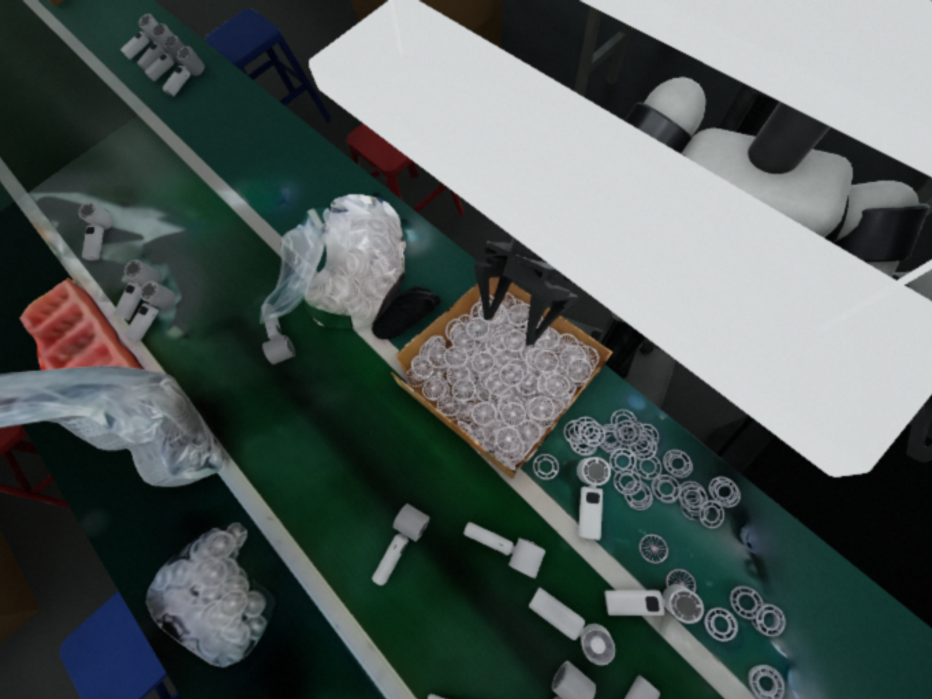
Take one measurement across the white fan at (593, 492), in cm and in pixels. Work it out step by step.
Real size ≈ 15.5 cm
Edges: (593, 456), (593, 538)
Apparent size = 538 - 456 = 82 px
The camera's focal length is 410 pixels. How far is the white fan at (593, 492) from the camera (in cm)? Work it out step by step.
Depth = focal length * real size / apparent size = 410 * 15.5 / 82 = 77.5 cm
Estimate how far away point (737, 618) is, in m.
0.741
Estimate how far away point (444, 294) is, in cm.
100.3
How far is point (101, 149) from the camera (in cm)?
129.0
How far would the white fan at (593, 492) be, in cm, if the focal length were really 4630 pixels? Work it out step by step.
Depth = focal length * real size / apparent size = 4630 * 15.5 / 82 = 875.2 cm
